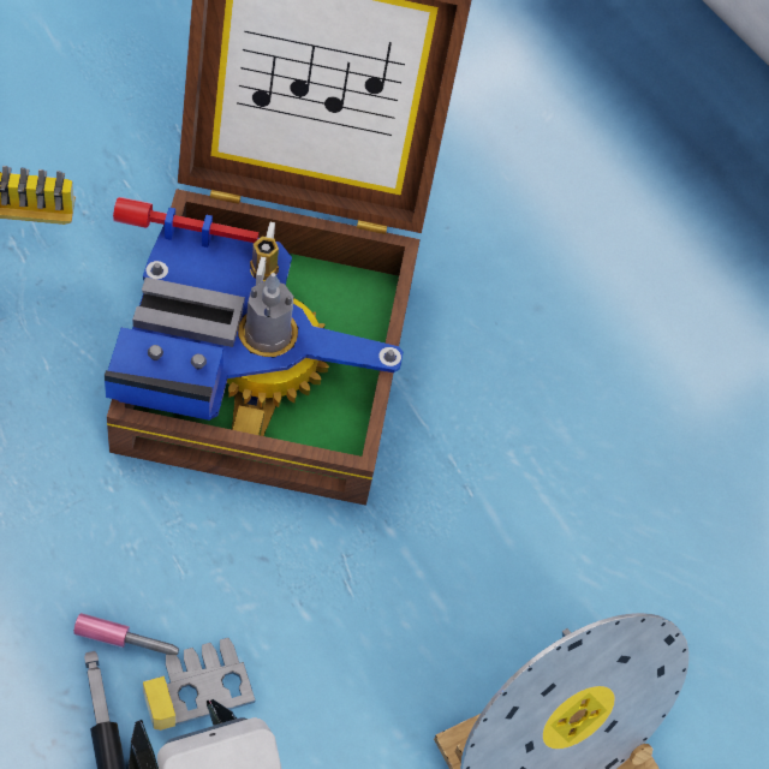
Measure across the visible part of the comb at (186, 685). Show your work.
True size ~ 5.7 cm
Opposite edges: (144, 698), (244, 668)
Size in pixels = sqrt((244 - 144)**2 + (698 - 668)**2) = 104 px
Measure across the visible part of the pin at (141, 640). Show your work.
True size ~ 5.7 cm
Opposite edges: (75, 623), (179, 651)
Size in pixels = sqrt((179 - 75)**2 + (651 - 623)**2) = 108 px
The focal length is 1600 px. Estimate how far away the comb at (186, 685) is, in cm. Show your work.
Distance = focal length * true size / size in pixels = 1600 * 5.7 / 104 = 87.7 cm
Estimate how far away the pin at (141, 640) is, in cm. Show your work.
Distance = focal length * true size / size in pixels = 1600 * 5.7 / 108 = 84.4 cm
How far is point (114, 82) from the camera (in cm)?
105.5
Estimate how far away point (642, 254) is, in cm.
103.1
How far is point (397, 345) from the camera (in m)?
0.922
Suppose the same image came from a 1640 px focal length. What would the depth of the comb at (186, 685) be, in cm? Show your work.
Distance = focal length * true size / size in pixels = 1640 * 5.7 / 104 = 89.9 cm
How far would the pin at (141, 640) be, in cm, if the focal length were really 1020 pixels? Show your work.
Distance = focal length * true size / size in pixels = 1020 * 5.7 / 108 = 53.8 cm
